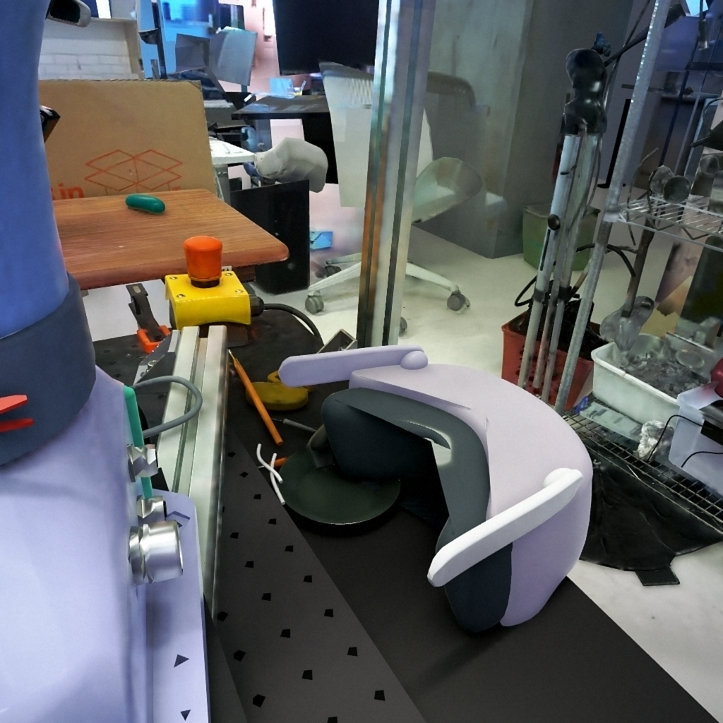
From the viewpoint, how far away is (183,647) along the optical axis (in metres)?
0.236

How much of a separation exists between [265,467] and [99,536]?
0.700 feet

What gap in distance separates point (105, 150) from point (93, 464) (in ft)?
2.843

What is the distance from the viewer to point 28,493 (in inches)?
7.36

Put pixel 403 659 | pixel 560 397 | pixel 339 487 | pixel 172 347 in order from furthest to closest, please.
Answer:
pixel 560 397 → pixel 172 347 → pixel 339 487 → pixel 403 659

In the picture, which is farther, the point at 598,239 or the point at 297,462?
the point at 598,239

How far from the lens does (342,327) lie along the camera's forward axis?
227.2 centimetres

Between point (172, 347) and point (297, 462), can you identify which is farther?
point (172, 347)

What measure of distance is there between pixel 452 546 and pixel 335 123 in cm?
227.6

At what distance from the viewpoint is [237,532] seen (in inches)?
14.11

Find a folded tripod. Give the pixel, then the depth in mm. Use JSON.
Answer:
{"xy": [593, 71], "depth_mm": 1265}

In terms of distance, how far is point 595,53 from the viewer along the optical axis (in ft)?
4.149

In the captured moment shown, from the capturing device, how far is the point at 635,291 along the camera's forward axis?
154.9cm

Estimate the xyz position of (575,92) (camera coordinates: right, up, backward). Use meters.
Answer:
(0.483, 0.607, -1.296)

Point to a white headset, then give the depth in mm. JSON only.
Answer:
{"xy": [401, 421], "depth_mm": 374}

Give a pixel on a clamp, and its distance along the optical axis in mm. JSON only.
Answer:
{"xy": [145, 331], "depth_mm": 564}

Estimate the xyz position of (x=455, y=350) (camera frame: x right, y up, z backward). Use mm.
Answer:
(352, 41, -2144)

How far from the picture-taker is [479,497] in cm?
31.6

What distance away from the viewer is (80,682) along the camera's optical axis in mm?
171

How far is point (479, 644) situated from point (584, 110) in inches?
50.67
